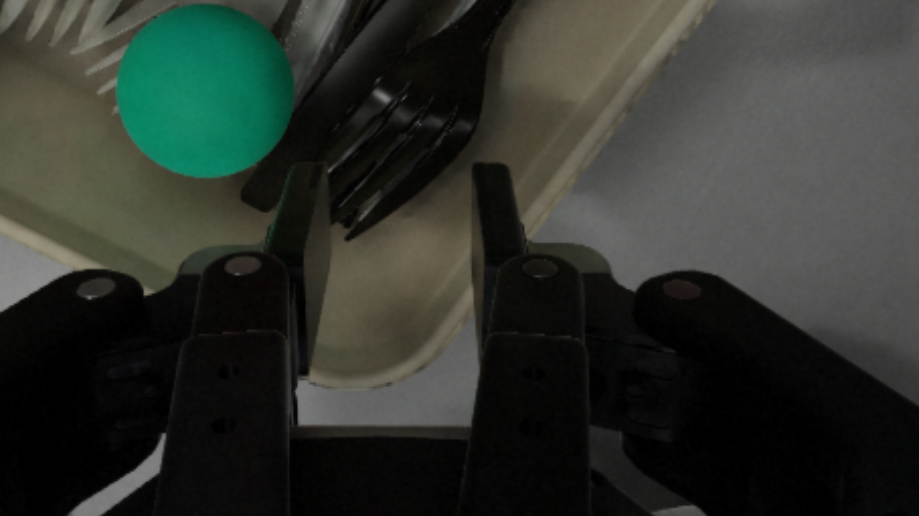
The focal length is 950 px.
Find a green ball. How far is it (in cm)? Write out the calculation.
Position in the image: (191, 116)
Opposite edges: (142, 28), (268, 153)
Size in pixels = sqrt((268 - 142)**2 + (153 - 28)**2) = 177 px
True size ~ 3.9 cm
Depth = focal length * true size / size in pixels = 950 * 3.9 / 177 = 20.9 cm
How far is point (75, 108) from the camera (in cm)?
23.2
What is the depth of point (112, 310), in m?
0.12
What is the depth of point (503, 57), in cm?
23.7
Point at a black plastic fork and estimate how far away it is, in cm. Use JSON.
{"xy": [411, 90], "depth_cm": 22.0}
